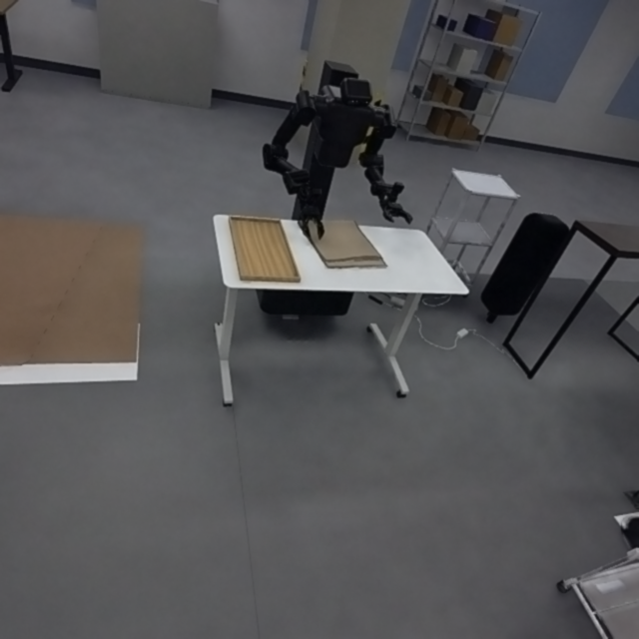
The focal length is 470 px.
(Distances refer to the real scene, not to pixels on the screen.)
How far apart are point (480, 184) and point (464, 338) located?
108.8 cm

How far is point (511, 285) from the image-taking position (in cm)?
323.7

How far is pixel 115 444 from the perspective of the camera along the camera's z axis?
84.29 inches

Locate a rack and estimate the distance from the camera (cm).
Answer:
(597,585), 207.1 cm

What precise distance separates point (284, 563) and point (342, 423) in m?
0.80

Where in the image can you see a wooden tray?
[255, 253]

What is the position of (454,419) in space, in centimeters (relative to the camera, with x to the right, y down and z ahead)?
(79.0, 58.6, 275.0)

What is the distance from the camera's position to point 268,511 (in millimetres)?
2069

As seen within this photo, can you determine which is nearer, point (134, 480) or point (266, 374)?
point (134, 480)

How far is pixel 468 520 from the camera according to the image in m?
2.27

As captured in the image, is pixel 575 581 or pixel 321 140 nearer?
pixel 575 581

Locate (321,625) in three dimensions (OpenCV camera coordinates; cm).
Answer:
(0.9, 115.7, 178.1)

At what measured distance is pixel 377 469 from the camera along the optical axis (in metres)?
2.37

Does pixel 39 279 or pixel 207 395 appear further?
pixel 39 279

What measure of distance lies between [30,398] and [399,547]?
183.5cm

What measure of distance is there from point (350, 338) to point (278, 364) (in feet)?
1.88

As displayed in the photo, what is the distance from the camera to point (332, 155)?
2.51 metres

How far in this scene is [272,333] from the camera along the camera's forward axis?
2945mm

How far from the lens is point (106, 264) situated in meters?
3.08
